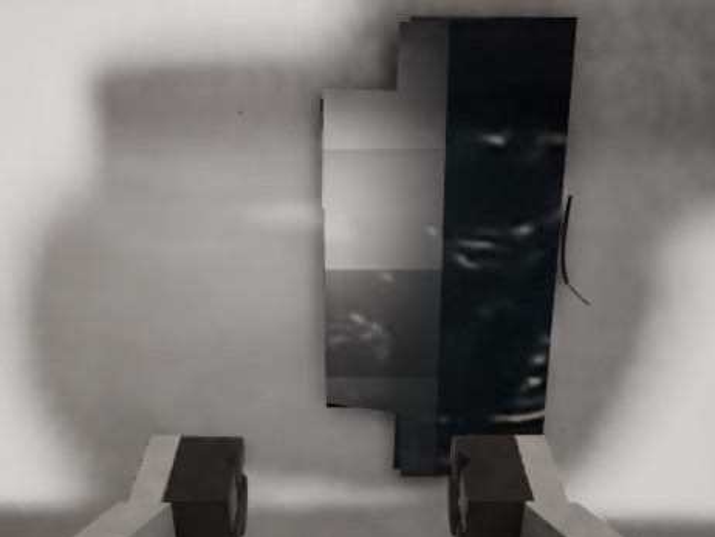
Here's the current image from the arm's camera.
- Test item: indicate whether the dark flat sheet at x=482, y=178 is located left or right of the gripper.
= right
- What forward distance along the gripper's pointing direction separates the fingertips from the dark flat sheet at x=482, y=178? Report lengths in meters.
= 0.128
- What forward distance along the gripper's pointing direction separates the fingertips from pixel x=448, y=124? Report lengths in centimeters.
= 13.0
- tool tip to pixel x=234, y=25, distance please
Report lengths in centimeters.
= 15.2
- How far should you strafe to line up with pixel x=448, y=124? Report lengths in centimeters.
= 3.0 right
